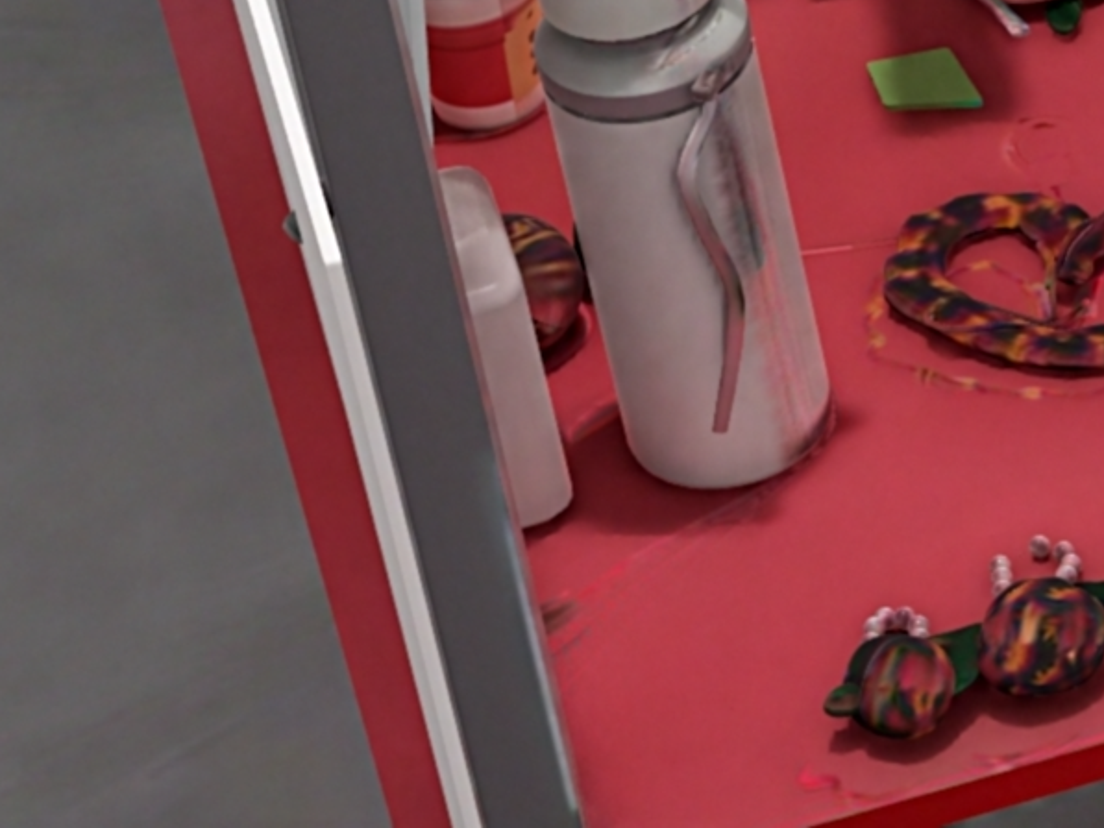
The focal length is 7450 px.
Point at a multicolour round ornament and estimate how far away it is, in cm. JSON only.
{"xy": [1029, 647], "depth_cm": 278.6}
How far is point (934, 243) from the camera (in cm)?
302.3
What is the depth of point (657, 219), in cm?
285.5
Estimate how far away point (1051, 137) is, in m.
3.084
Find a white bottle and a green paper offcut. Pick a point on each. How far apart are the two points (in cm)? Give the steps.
White bottle: at (677, 109), depth ≈ 283.1 cm
Green paper offcut: at (918, 89), depth ≈ 312.0 cm
Offset across the image ≈ 9.7 cm
Depth offset = 312.0 - 283.1 = 28.9 cm
Distance = √(offset across the image² + depth offset²) = √(9.7² + 28.9²) = 30.5 cm
